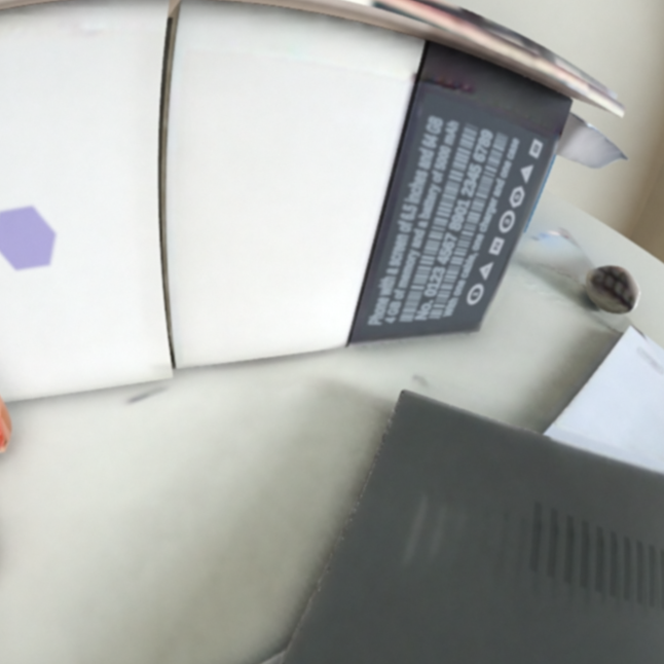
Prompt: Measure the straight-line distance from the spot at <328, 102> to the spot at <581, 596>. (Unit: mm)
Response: 124

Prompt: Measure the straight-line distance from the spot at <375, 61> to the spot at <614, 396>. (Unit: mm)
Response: 139

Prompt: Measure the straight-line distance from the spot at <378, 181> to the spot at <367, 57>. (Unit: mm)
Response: 32

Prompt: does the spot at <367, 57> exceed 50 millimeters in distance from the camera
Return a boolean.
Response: True

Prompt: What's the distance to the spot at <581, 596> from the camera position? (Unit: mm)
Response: 66

